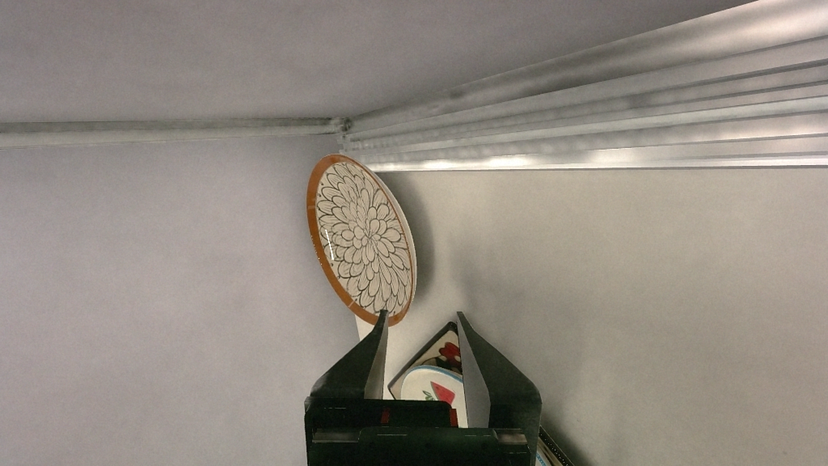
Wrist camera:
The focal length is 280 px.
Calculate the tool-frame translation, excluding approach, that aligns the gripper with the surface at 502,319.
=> right: 72 millimetres; down: 16 millimetres
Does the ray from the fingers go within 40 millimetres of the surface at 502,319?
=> no
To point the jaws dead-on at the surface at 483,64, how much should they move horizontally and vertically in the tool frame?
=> right: 46 millimetres; up: 187 millimetres
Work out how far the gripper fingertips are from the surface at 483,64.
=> roughly 197 millimetres
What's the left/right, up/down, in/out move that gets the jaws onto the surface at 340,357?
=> left: 142 millimetres; down: 217 millimetres; forward: 282 millimetres
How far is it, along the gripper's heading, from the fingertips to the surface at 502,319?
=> roughly 45 millimetres
